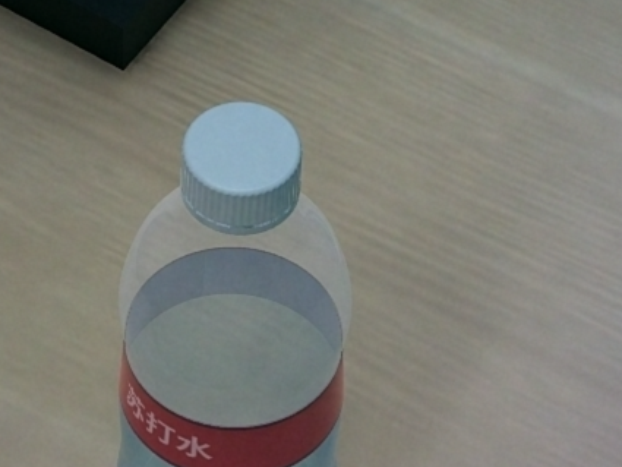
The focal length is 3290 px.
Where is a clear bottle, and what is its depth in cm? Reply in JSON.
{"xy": [253, 371], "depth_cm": 84.4}
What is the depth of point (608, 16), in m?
1.07
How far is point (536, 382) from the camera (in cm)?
98.5
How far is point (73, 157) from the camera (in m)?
1.03
